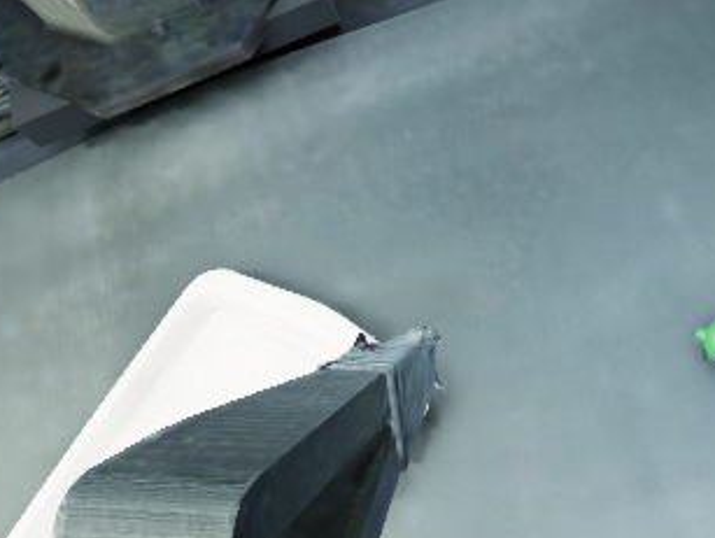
Q: Looking at this photo, what's the depth of the surface at [629, 108]?
(1) 7 inches
(2) 26 inches
(3) 14 inches
A: 3
Q: Looking at this photo, what's the depth of the surface at [173, 80]?
(1) 30 inches
(2) 17 inches
A: 2
Q: Looking at this photo, what's the depth of the surface at [462, 280]?
(1) 61 inches
(2) 130 inches
(3) 14 inches
(4) 29 inches
A: 3
Q: Looking at this photo, what's the depth of the surface at [534, 506]?
(1) 11 inches
(2) 5 inches
A: 1
Q: Looking at this photo, what's the depth of the surface at [345, 289]?
(1) 29 inches
(2) 56 inches
(3) 15 inches
A: 3
